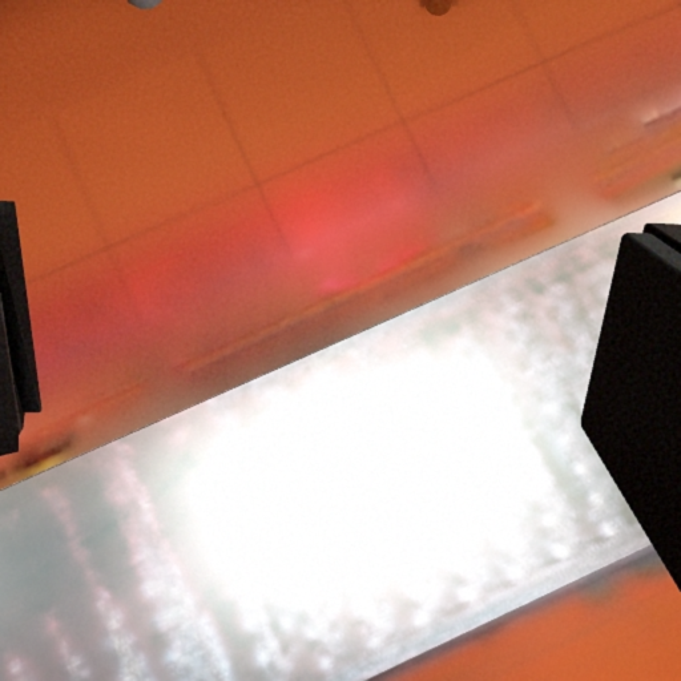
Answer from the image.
Tell me the distance from the viewpoint to pixel (123, 607).
59.9 cm
Compute the depth of pixel (488, 487) in camera coordinates.
61.7 cm
Depth reading at pixel (644, 363)?
7.4 cm
I'd like the distance from the camera to pixel (438, 490).
61.5 cm
Find the real distance, not the image one, between pixel (488, 487) and pixel (383, 514).
9.8 cm
How far into the scene is pixel (233, 431), counting from the camera?
61.6 cm
